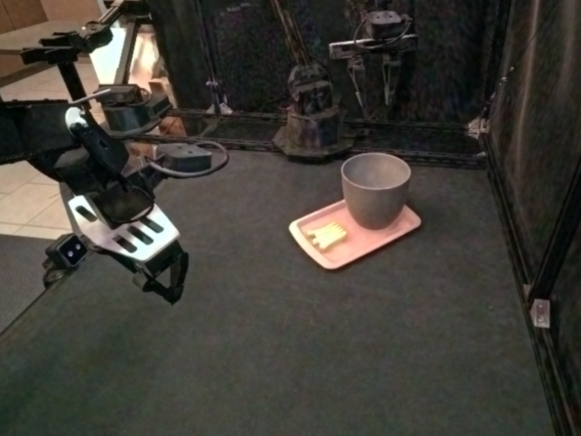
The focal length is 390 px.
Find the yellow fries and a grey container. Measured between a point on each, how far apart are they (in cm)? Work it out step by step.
Yellow fries: at (338, 235), depth ≈ 70.2 cm
Grey container: at (386, 194), depth ≈ 65.8 cm
Difference in the image plane ≈ 11.0 cm
Depth difference = 70.2 − 65.8 = 4.4 cm
Distance = √(difference in the image plane² + depth difference²) = √(11.0² + 4.4²) = 11.8 cm
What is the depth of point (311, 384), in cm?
49.2
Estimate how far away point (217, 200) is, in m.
0.82
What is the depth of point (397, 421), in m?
0.46
